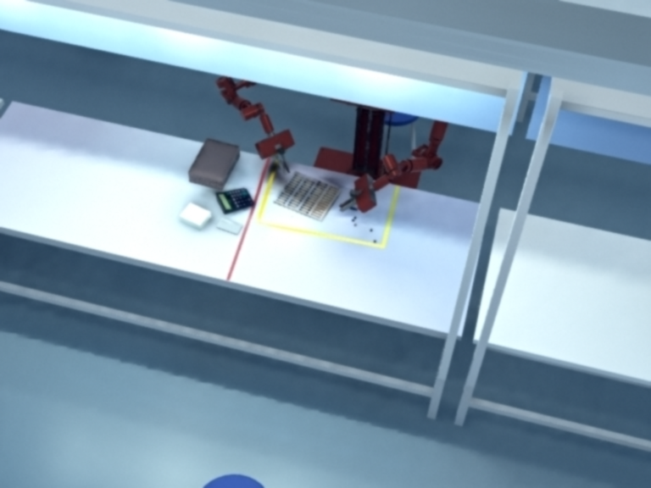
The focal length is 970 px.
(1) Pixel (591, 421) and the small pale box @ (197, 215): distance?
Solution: I get 2.08 m.
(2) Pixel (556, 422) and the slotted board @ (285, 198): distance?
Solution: I get 1.57 m.
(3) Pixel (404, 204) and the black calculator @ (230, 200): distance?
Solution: I get 0.78 m.
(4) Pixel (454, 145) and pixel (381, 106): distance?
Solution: I get 2.26 m.
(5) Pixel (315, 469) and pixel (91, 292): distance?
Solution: I get 1.49 m.
